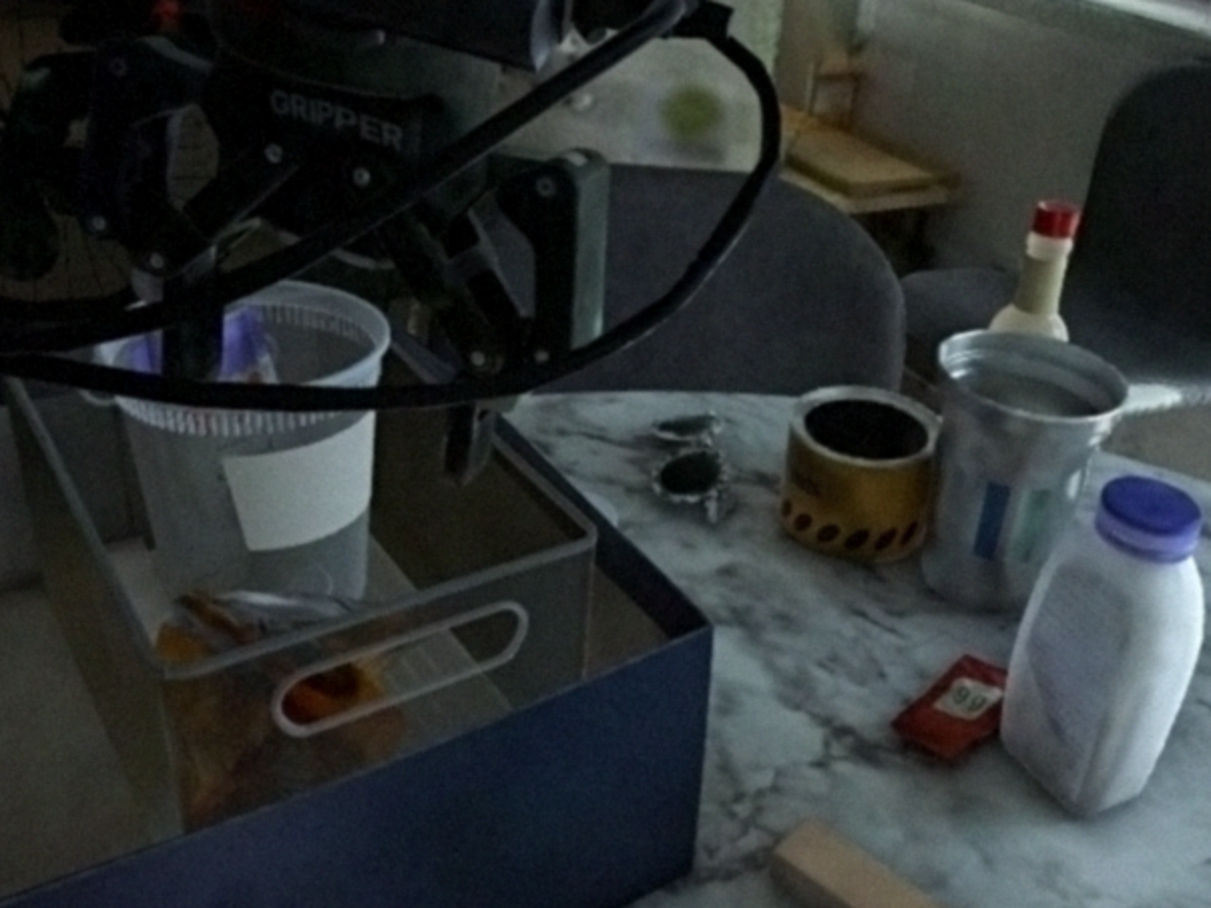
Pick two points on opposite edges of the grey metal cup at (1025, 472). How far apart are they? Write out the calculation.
Actual size ≈ 14.5 cm
Edges: (1016, 612), (1036, 333)
Size in pixels = √((1036 − 1016)² + (612 − 333)²) = 280 px
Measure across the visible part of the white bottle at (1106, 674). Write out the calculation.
Actual size ≈ 6.8 cm
Edges: (1016, 641), (1180, 701)
Size in pixels = √((1180 − 1016)² + (701 − 641)²) = 175 px
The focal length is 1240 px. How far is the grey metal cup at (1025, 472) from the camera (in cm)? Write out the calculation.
Depth = focal length × actual size ÷ size in pixels = 1240 × 14.5 ÷ 280 = 64.2 cm
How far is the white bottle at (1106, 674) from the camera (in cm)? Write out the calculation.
Depth = focal length × actual size ÷ size in pixels = 1240 × 6.8 ÷ 175 = 48.2 cm
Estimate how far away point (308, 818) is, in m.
0.338
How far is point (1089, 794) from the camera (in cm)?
50.5
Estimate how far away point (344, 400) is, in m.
0.199
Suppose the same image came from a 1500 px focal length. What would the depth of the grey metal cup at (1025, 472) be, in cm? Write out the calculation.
Depth = focal length × actual size ÷ size in pixels = 1500 × 14.5 ÷ 280 = 77.7 cm
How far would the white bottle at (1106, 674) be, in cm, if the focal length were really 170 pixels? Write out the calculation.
Depth = focal length × actual size ÷ size in pixels = 170 × 6.8 ÷ 175 = 6.6 cm
